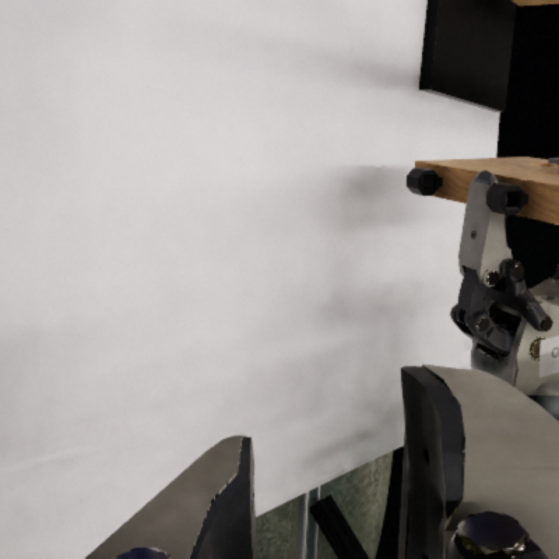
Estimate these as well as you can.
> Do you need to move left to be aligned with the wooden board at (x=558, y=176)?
no
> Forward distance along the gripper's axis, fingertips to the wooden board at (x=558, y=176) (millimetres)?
I'd say 273 mm.
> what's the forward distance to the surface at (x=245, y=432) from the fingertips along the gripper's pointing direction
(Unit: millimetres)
Roughly 281 mm.
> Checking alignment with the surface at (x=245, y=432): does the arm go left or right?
Pretty sure it's left.
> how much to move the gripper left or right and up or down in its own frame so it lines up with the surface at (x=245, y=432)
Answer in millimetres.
You'd move 56 mm left and 160 mm down.
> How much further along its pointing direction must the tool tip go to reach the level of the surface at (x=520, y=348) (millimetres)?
About 257 mm.
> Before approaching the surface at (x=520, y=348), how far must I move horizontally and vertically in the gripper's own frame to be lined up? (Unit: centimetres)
Go 9 cm right and 10 cm down.
